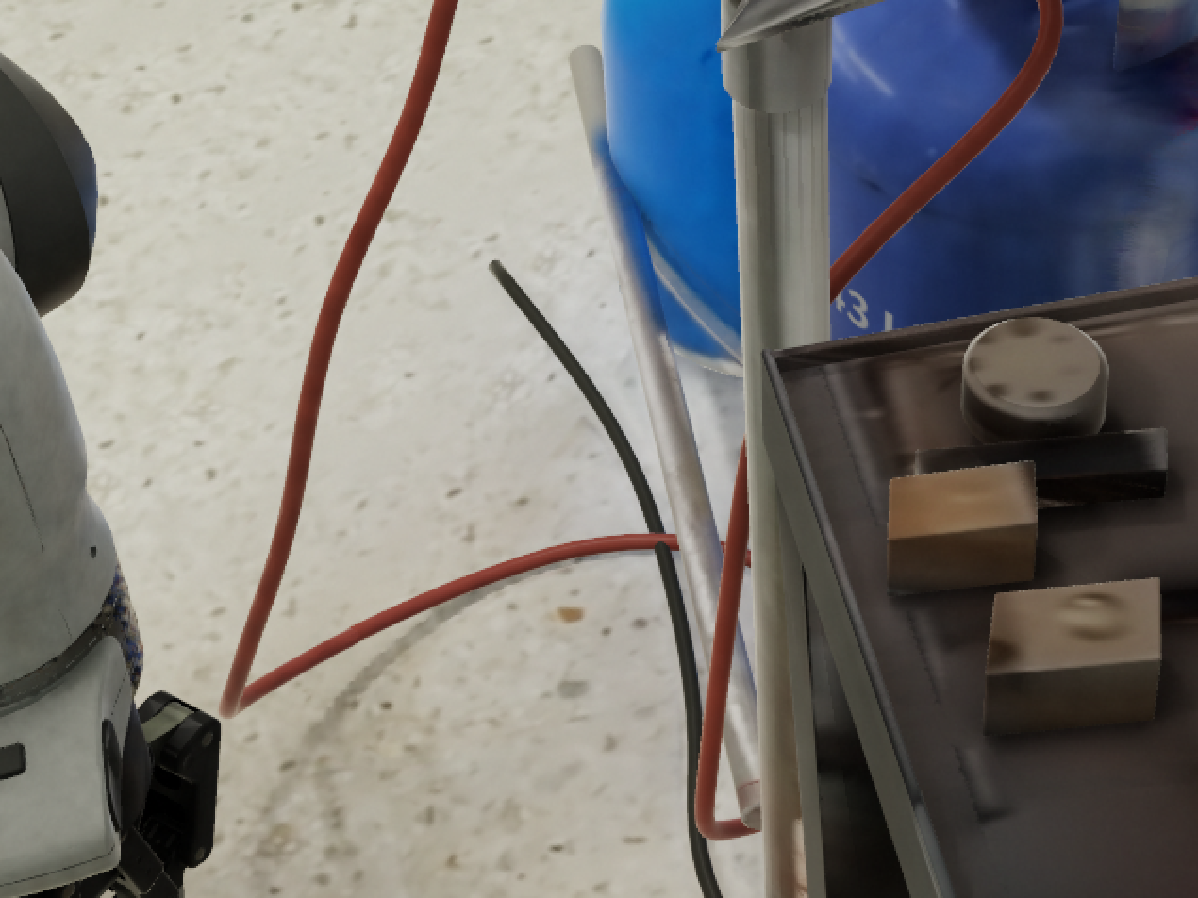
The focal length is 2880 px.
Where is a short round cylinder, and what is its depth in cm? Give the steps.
Location: (1046, 372)
Edges: (962, 380), (1107, 380)
Span in the image = 1107 - 962 = 145 px
Physical span ≈ 5.9 cm
Distance from the camera = focal length * physical span / span in the image = 2880 * 5.9 / 145 = 117.2 cm
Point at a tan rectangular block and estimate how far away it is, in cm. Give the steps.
Location: (942, 508)
Edges: (888, 536), (1037, 519)
Span in the image = sqrt((1037 - 888)^2 + (536 - 519)^2) = 150 px
Physical span ≈ 5.8 cm
Distance from the camera = focal length * physical span / span in the image = 2880 * 5.8 / 150 = 111.4 cm
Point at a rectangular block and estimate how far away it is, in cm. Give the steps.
Location: (1106, 681)
Edges: (986, 665), (1160, 648)
Span in the image = sqrt((1160 - 986)^2 + (665 - 648)^2) = 175 px
Physical span ≈ 6.5 cm
Distance from the camera = focal length * physical span / span in the image = 2880 * 6.5 / 175 = 107.0 cm
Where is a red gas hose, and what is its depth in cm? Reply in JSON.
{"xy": [370, 210], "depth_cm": 155.6}
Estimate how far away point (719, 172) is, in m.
2.182
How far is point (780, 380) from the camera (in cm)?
120.8
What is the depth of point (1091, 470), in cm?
115.3
